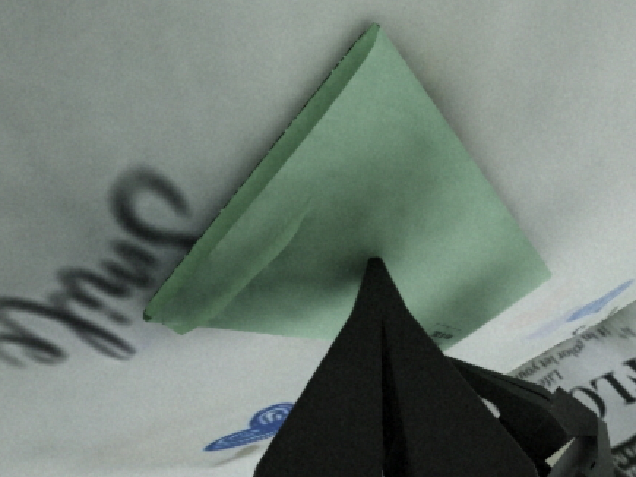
**Tell me the depth offset from the flat green rectangle seen at [323, 231] to the spot at [279, 378].**
9 centimeters farther.

**How far apart, point to point, are the flat green rectangle seen at [323, 231] and the spot at [279, 378]?**
~13 centimeters

**Okay, the spot at [528, 89] versus the spot at [625, 313]: which one's closer to the camera?**
The spot at [528, 89].

**Depth of the spot at [271, 223] from the viewer?**
Maybe 8 centimeters.

**Tell me whether the spot at [218, 220] is closer to the camera than the spot at [553, 318]. Reply YES or NO.**
YES

**Say the depth of the spot at [190, 448].**
Estimated at 22 centimeters.

